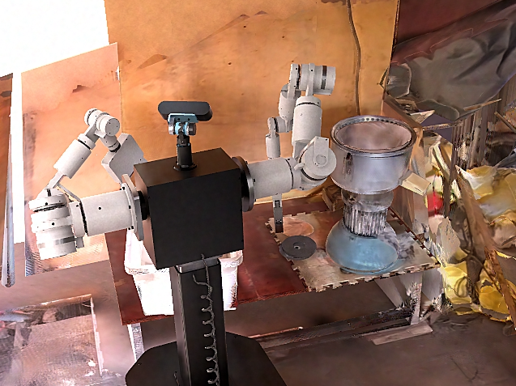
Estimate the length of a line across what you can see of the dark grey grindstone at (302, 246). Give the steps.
Actual span ≈ 14.7 cm
Edge pixels: (282, 246), (316, 246)
Span in pixels = 316 - 282 = 34 px
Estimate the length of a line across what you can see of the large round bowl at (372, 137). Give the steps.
Actual span ≈ 28.3 cm
Edge pixels: (336, 137), (411, 137)
Span in pixels = 411 - 336 = 75 px
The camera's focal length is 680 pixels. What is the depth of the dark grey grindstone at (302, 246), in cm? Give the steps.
Depth = focal length * actual span / span in pixels = 680 * 14.7 / 34 = 294.0 cm
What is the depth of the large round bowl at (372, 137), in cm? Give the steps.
Depth = focal length * actual span / span in pixels = 680 * 28.3 / 75 = 256.6 cm
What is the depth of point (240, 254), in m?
2.504
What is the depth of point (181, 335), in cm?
223.4
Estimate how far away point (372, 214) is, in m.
2.716
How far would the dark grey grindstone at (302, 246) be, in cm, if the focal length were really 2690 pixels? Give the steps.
Depth = focal length * actual span / span in pixels = 2690 * 14.7 / 34 = 1163.0 cm
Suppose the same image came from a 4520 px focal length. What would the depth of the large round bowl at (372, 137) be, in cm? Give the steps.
Depth = focal length * actual span / span in pixels = 4520 * 28.3 / 75 = 1705.5 cm
